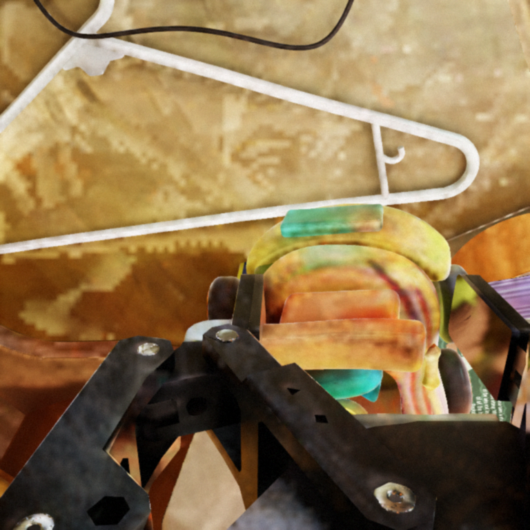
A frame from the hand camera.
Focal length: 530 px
**Work out how far the thin black cable at pixel (280, 45) is from the camera's viewpoint. Give it in cm. Roughly is fine. Say it as you would aloud.**
Twenty-six centimetres.

**Work out how far the white hanger at pixel (87, 51) is from the camera's viewpoint. Give it in cm. Roughly is fine. Say it as you would aloud.**
Twenty-nine centimetres.

**Figure out whether the thin black cable at pixel (280, 45) lies left or right of the hand.**
Left.

**How much left-right adjustment before the fingers are lined up with the white hanger at pixel (87, 51) in cm? Roughly is fine. Say it as you would aloud.**
Twelve centimetres to the left.

**Would the jaws have to travel up or down in the wrist-cam image to be aimed directly at the white hanger at pixel (87, 51)?**
Up.

